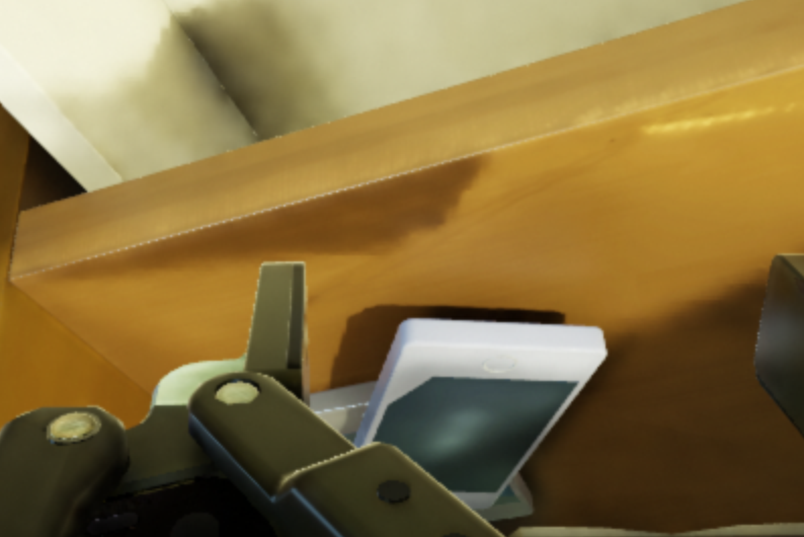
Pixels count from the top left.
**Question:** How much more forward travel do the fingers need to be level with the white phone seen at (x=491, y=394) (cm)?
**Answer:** Roughly 8.0 cm ahead of the tips.

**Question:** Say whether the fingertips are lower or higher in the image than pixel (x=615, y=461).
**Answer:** The fingertips are higher in the image.

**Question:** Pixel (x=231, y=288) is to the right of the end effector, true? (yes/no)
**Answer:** No.

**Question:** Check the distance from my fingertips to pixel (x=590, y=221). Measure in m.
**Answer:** About 0.071 m.

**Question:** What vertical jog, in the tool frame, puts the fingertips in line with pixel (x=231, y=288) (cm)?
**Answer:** Move 3.3 cm down.

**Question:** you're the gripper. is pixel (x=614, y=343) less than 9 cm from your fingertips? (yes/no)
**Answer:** No.

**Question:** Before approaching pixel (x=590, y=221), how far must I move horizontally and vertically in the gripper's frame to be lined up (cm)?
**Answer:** The gripper should go 2.7 cm right and 1.1 cm down.

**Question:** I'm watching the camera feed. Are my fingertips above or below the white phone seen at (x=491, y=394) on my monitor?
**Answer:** The fingertips appear above the white phone seen at (x=491, y=394) in the camera image.

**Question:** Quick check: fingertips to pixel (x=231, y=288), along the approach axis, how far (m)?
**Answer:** It's 0.077 m.

